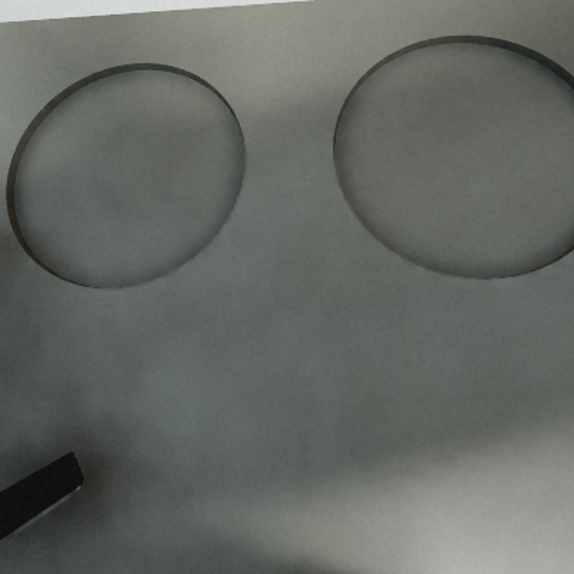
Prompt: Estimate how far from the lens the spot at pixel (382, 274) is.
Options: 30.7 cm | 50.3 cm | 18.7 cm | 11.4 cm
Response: 11.4 cm

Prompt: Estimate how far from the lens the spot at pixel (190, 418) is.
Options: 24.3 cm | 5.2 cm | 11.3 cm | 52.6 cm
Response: 11.3 cm

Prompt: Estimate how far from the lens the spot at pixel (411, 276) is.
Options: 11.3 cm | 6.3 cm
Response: 11.3 cm

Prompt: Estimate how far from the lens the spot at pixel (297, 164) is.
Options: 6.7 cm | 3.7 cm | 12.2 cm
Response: 12.2 cm

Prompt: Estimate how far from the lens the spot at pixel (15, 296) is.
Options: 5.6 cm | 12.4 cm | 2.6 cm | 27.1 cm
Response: 12.4 cm

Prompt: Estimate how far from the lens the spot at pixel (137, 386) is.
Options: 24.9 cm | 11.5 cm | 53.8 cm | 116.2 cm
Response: 11.5 cm

